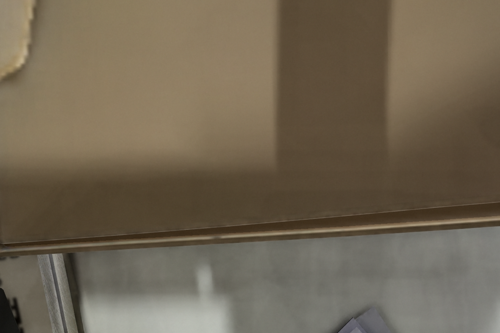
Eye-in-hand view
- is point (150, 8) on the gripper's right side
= no
